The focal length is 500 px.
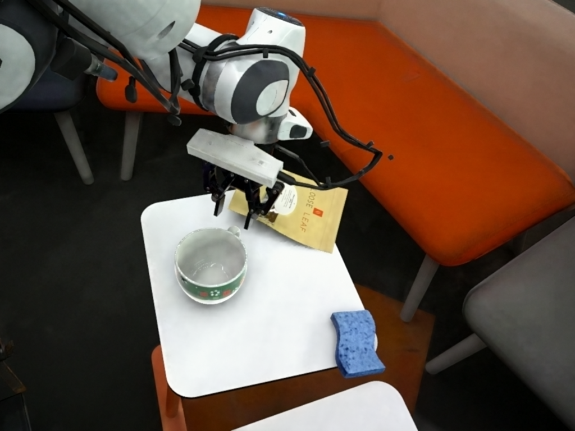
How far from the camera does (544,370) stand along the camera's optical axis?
1.080m

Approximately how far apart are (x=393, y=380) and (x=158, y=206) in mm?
912

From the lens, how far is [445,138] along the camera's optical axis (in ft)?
5.009

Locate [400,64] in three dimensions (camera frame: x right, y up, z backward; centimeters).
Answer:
(39.8, 53.5, -176.8)

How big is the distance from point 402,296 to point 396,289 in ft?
0.096

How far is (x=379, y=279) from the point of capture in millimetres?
1718

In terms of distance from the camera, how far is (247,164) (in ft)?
2.268

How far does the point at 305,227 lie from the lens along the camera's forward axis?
99.2 centimetres

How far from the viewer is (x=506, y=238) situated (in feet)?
4.517

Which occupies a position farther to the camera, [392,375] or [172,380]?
[392,375]

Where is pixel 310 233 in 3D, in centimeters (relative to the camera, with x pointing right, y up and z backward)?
(4.5, -3.5, -98.8)

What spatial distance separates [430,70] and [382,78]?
20.6 cm

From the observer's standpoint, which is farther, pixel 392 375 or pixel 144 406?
pixel 392 375

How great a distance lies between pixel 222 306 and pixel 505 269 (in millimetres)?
771

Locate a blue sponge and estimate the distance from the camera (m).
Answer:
(359, 344), 0.832 m

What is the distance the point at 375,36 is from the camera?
6.148ft

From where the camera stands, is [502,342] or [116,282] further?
[116,282]

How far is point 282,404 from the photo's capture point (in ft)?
4.595
